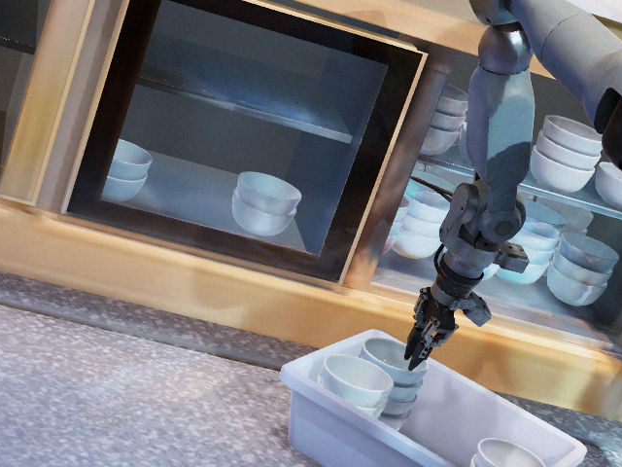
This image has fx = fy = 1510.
In this image, the depth of the spot at pixel (529, 131) is roughly 209 cm.
The estimated distance from the spot at pixel (493, 38) to the spot at pixel (516, 264) is 39 cm.
By my estimate, the spot at pixel (608, 177) is 261 cm from the camera.
By my estimate, the spot at pixel (516, 264) is 226 cm from the camera.
Between the spot at pixel (192, 231) and the spot at pixel (493, 38), the more distant from the lens is the spot at pixel (192, 231).
The spot at pixel (370, 162) lies at roughly 241 cm from the camera.
